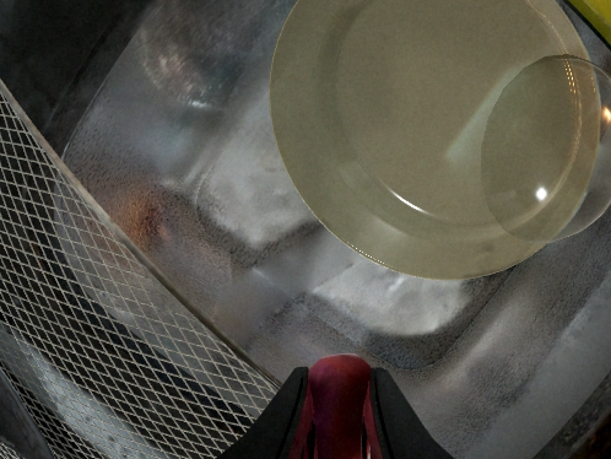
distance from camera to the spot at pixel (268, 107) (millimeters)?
approximately 239 mm
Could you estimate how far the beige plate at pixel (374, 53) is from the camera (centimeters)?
approximately 20.0 cm
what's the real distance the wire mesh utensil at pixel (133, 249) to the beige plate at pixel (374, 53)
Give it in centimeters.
approximately 16.1 cm
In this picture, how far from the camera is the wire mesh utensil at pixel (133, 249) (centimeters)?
approximately 11.5 cm
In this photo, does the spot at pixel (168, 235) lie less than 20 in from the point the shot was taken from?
yep
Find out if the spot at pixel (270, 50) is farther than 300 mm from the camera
nope
